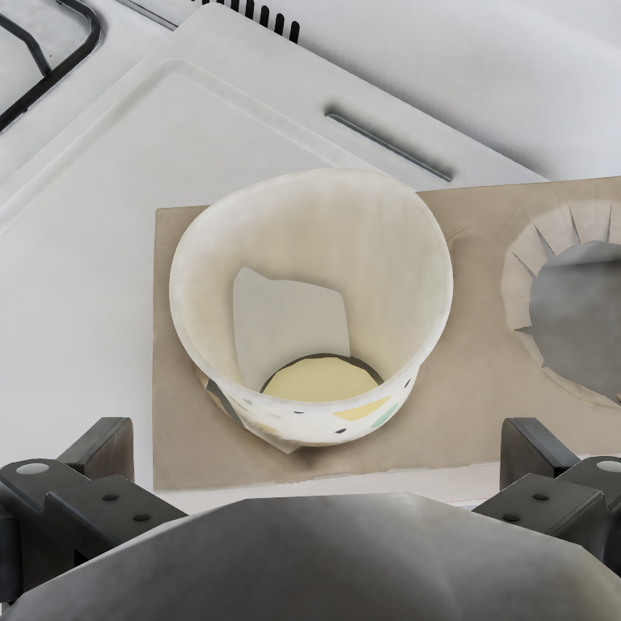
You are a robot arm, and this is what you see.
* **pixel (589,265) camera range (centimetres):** 35.8
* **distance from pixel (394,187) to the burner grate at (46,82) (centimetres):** 31.0
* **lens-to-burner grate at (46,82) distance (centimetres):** 46.5
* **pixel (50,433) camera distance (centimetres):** 32.3
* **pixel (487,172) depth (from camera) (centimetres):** 38.5
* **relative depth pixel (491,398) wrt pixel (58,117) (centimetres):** -20.7
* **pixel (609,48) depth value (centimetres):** 34.1
